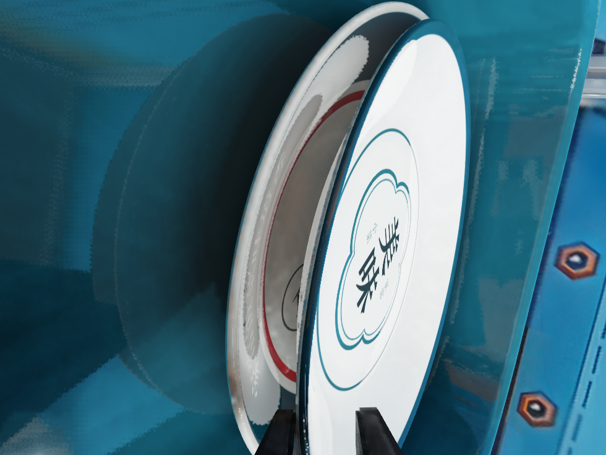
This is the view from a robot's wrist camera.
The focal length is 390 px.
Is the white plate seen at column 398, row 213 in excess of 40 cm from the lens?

No.

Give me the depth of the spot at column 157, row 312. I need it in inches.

The camera is 4.1 in from the spot at column 157, row 312.

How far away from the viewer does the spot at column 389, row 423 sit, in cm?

18.1 cm, roughly.

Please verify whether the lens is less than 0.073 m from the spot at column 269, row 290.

No.

